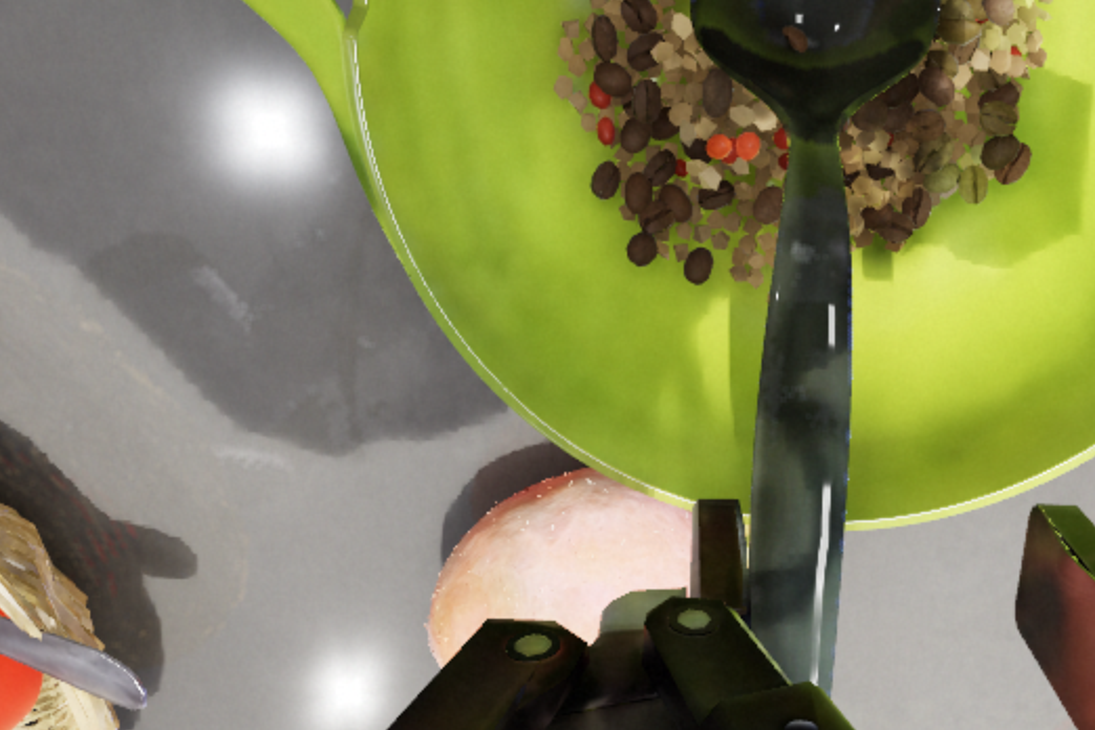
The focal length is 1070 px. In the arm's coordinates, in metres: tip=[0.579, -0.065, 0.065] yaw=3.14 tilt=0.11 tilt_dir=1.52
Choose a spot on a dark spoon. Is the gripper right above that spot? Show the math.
Dark spoon: at (854, 5)
Where the gripper would land: (828, 376)
Error right in the image ~ 0.008 m
Error up in the image ~ 0.067 m
Image right, in the arm's axes = (cos(yaw), sin(yaw)) = (cos(3.14), sin(3.14)) = (-1.000, 0.002)
Image up, in the arm's axes = (-sin(yaw), cos(yaw)) = (-0.002, -1.000)
Move = error right * image right + error up * image up = 0.008 * (-1.000, 0.002) + 0.067 * (-0.002, -1.000) = (-0.008, -0.067) m
Goal = tip + move = (0.579, -0.065) + (-0.008, -0.067) = (0.571, -0.132) m
Distance to move = sqrt((-0.008)**2 + (-0.067)**2) = 0.067 m
Lined up (within 0.02 m)? 0.067 >= 0.02, so no
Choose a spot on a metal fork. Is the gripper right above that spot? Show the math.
Metal fork: at (80, 659)
Where the gripper would land: (828, 376)
Error right in the image ~ -0.195 m
Error up in the image ~ -0.094 m
Image right, in the arm's axes = (cos(yaw), sin(yaw)) = (cos(3.14), sin(3.14)) = (-1.000, 0.002)
Image up, in the arm's axes = (-sin(yaw), cos(yaw)) = (-0.002, -1.000)
Move = error right * image right + error up * image up = -0.195 * (-1.000, 0.002) + (-0.094) * (-0.002, -1.000) = (0.195, 0.094) m
Goal = tip + move = (0.579, -0.065) + (0.195, 0.094) = (0.774, 0.029) m
Distance to move = sqrt(0.195**2 + 0.094**2) = 0.216 m
Lined up (within 0.02 m)? 0.216 >= 0.02, so no
